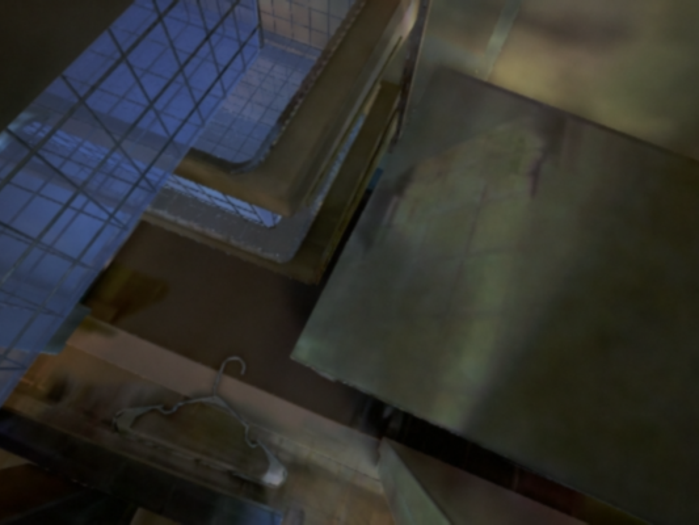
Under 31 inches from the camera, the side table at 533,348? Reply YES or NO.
YES.
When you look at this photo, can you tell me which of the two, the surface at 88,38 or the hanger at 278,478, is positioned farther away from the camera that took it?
hanger at 278,478
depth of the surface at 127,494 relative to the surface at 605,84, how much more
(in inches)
7.4
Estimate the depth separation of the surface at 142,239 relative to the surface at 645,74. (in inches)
21.1
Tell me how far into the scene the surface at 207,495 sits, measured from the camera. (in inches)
28.4
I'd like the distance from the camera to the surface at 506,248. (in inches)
18.8
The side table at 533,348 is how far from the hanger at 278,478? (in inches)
26.9
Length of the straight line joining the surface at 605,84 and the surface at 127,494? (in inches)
46.0
